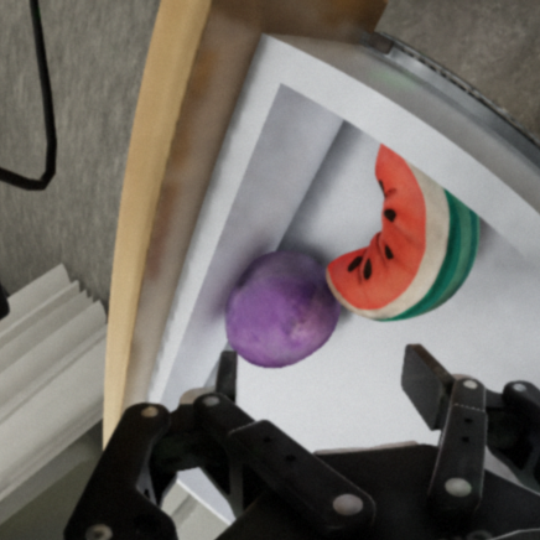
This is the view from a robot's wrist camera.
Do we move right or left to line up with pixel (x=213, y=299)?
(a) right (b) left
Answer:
(b)
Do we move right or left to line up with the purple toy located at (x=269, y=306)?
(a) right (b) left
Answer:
(b)
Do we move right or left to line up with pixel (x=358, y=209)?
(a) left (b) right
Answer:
(b)
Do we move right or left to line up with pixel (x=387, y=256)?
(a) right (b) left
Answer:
(a)
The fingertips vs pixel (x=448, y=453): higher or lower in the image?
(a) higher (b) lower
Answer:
(a)
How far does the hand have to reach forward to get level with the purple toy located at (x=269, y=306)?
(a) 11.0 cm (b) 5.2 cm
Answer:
(b)
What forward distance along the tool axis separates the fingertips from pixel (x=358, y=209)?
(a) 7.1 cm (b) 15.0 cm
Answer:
(a)
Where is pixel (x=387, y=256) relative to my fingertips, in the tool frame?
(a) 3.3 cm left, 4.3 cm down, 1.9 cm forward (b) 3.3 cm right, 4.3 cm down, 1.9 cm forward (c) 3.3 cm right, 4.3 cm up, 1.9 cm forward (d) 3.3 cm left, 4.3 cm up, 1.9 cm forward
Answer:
(c)
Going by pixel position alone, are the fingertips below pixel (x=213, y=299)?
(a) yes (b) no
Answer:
(a)
